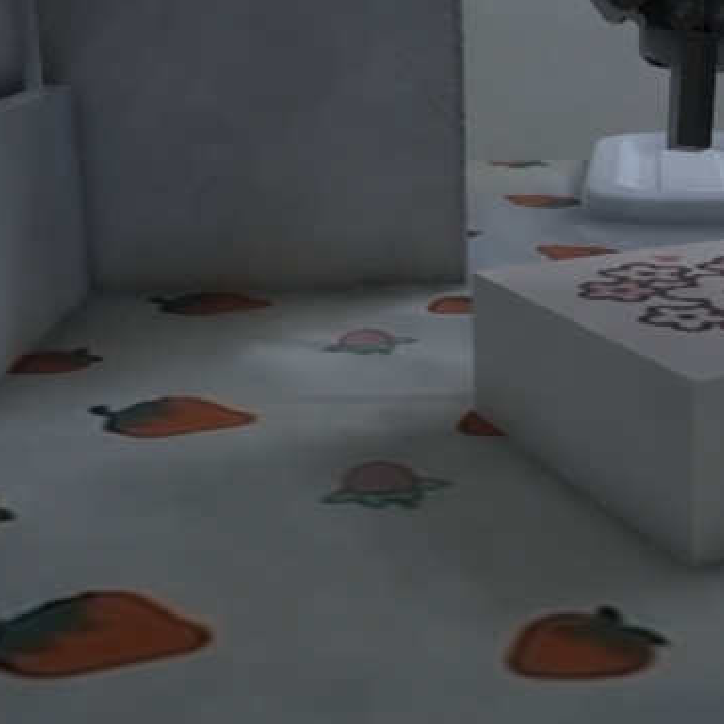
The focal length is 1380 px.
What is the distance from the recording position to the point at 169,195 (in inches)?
22.56

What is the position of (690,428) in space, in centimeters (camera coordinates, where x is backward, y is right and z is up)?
(-30.5, 7.3, -1.5)

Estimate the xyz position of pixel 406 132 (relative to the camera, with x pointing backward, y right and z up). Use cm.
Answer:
(-55.8, 1.8, 9.3)

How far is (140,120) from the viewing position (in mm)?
565

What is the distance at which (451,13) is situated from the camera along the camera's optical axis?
54.3 cm

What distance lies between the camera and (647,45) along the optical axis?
1.466 feet

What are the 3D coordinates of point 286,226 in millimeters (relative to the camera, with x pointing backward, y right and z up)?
(-573, -31, 56)

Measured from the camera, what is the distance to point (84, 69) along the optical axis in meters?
0.560

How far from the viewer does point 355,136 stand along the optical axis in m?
0.560

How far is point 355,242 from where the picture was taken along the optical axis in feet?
1.881

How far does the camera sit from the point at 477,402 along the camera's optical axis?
41.8cm

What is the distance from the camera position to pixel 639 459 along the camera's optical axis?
32.9cm
